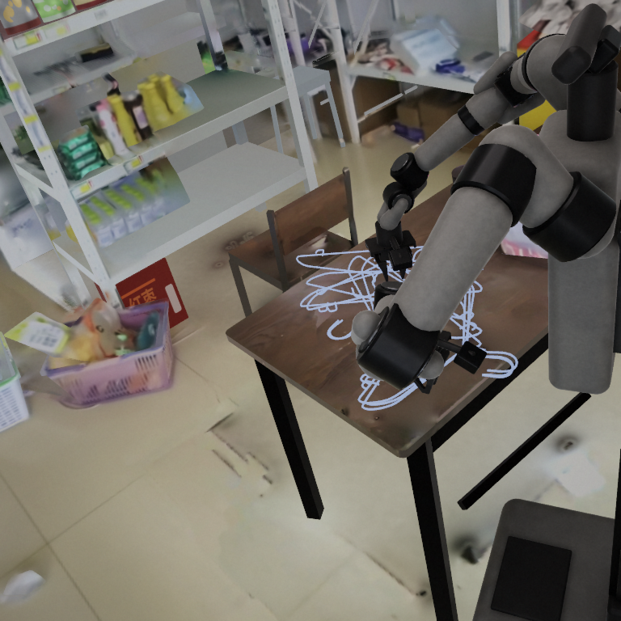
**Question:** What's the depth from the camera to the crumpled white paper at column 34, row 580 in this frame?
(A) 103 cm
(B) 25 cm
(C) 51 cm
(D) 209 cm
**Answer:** D

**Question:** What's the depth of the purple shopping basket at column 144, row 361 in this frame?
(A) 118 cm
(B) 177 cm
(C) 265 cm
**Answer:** C

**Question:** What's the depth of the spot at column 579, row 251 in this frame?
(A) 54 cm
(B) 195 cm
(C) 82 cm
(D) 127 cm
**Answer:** C

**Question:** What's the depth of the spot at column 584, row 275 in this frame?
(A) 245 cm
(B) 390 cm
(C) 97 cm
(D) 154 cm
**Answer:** C

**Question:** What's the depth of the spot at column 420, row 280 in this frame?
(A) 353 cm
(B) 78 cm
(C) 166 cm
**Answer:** B

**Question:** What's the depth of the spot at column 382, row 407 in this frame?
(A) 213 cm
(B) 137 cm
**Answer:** B

